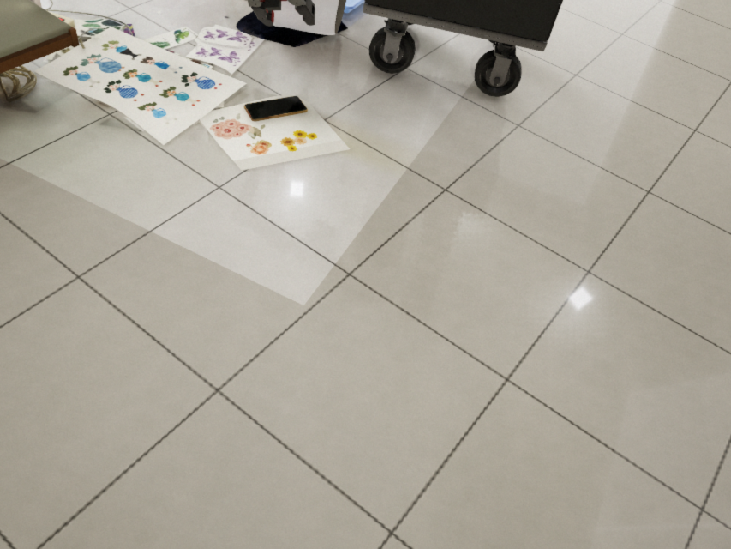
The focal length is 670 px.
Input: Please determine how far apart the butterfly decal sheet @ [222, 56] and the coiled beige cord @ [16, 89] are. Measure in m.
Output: 0.59
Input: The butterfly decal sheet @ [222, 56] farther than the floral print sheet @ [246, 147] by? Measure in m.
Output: 0.28
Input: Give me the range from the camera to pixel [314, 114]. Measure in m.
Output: 1.89
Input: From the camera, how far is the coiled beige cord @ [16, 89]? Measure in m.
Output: 1.77
